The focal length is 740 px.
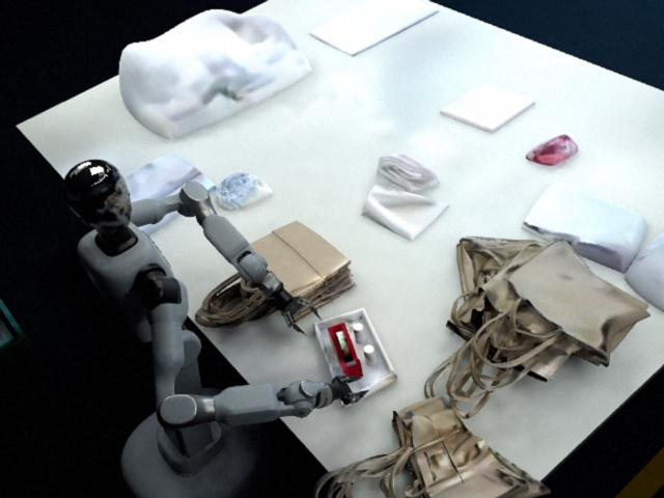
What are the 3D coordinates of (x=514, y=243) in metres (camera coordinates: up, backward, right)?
(0.021, -2.718, 0.671)

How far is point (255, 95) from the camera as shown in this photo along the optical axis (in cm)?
375.0

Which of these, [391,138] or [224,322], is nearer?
[224,322]

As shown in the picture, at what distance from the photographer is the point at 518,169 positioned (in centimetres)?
311.6

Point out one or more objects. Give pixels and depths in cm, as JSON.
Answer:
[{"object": "tote", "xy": [557, 355], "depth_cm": 228.3}, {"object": "flat white slab", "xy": [496, 110], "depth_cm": 339.9}, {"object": "puffy white block", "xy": [601, 225], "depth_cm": 275.2}, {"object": "folded white sheet", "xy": [392, 205], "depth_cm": 303.4}]

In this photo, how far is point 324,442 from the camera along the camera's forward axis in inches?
91.49

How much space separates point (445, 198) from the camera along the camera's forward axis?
305.3cm

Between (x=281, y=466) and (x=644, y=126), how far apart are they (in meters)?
2.143

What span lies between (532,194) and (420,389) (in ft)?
3.407

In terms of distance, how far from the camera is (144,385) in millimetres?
3553

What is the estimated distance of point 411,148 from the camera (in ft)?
10.902

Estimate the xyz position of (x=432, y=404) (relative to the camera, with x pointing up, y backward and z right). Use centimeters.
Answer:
(-48.4, -230.4, 31.3)

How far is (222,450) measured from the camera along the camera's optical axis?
9.580 ft

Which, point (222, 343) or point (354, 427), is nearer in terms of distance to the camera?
point (354, 427)

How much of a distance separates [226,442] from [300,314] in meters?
0.664

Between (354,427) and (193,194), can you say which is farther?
(193,194)

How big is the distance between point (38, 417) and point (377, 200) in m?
1.923

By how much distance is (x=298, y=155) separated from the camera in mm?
3413
